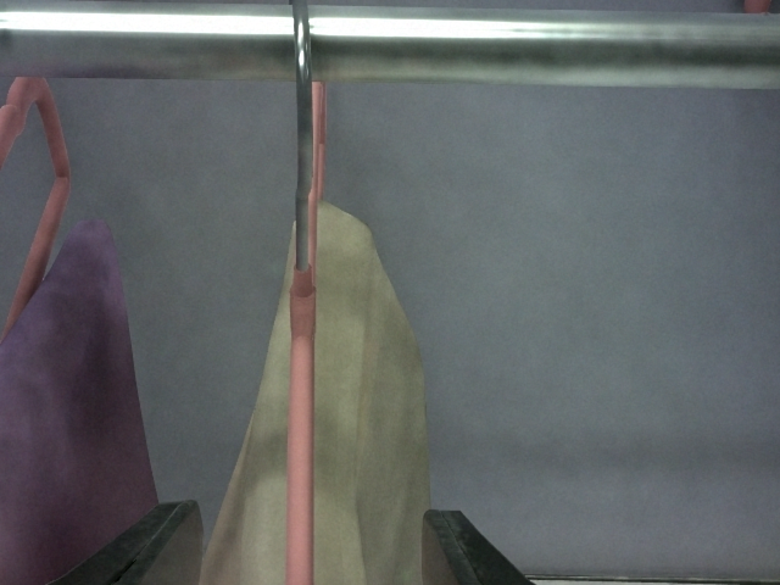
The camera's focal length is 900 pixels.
Measured at the fingertips, my distance to the pink hanger located at (305, 549) is 59 mm.
The surface at (428, 21) sits 102 mm from the gripper's fingertips.
The distance separating the surface at (139, 503) from the fingertips is 248 mm.
The lateral offset of the surface at (385, 457) from the gripper fingertips is 13 mm to the right.
Measured along the approach axis, the fingertips are short of the surface at (385, 457) by 153 mm.
